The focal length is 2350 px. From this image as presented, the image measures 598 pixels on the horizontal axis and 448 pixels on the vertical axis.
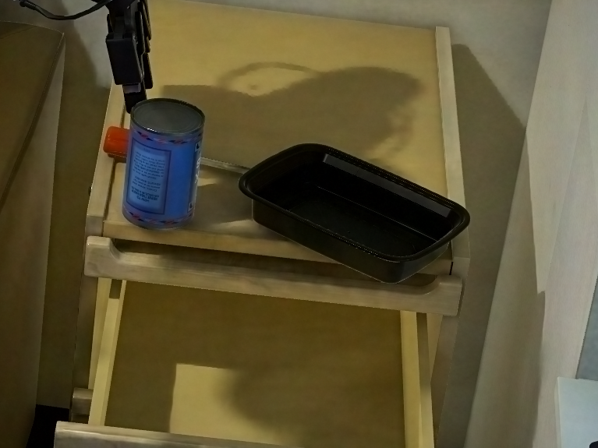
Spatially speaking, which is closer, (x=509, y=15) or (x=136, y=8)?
(x=136, y=8)

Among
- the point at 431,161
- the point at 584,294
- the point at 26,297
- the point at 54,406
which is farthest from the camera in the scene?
the point at 54,406

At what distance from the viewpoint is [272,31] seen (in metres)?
2.810

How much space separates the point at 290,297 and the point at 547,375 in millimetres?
272

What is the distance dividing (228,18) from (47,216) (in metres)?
0.345

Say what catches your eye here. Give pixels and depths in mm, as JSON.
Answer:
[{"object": "black tray", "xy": [412, 223], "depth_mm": 2433}, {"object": "blue canister", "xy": [167, 192], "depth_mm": 2350}]

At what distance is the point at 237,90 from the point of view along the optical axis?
2.664 meters

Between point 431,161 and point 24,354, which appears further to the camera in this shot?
point 24,354

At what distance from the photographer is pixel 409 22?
9.493ft

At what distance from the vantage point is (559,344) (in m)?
2.306

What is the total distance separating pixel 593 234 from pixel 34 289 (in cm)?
94.8

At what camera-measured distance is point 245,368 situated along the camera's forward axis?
98.65 inches

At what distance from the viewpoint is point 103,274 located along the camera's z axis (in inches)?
93.90

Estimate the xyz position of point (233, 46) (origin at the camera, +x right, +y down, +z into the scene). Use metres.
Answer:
(-0.077, -0.209, 2.762)

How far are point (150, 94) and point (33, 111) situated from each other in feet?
0.448

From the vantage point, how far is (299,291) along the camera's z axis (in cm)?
239.1

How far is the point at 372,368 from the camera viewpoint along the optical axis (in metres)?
2.536

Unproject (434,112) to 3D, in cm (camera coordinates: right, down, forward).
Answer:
(15.4, -12.7, 267.7)
